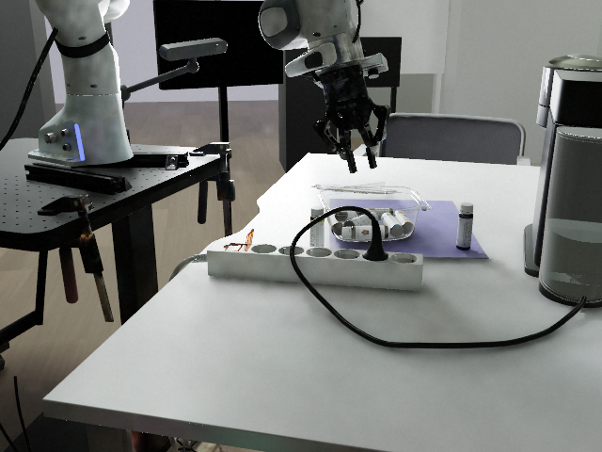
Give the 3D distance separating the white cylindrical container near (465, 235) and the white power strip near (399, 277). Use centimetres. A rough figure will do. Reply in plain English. Best guess: 20 cm.
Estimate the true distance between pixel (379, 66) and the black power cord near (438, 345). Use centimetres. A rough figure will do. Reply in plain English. I get 56 cm.
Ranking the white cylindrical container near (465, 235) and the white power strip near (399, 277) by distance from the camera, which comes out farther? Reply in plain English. The farther one is the white cylindrical container.
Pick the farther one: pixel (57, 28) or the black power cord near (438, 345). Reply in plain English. Farther: pixel (57, 28)
